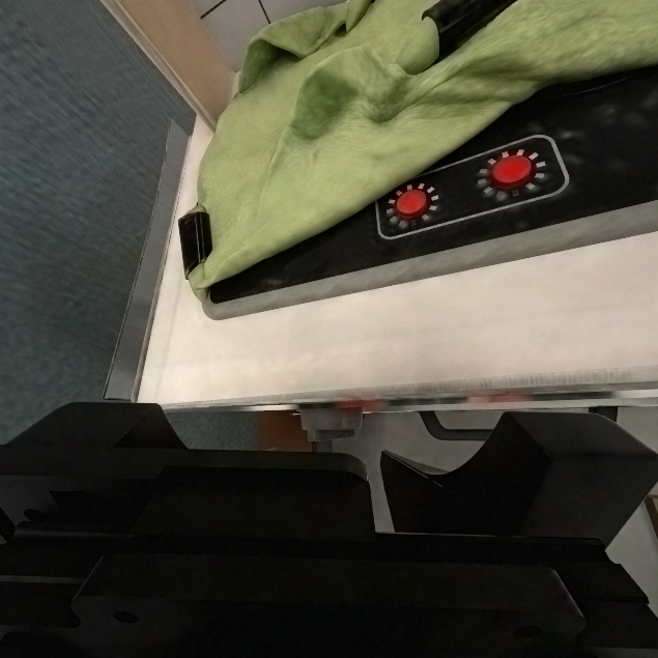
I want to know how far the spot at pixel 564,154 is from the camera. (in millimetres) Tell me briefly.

Close to 95 millimetres.

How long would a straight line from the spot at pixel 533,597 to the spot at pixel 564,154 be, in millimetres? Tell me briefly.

Straight line: 131 millimetres.

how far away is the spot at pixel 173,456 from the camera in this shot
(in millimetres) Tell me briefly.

Depth: 38 millimetres.

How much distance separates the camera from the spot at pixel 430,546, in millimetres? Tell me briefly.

The spot at pixel 430,546 sits about 35 millimetres away.

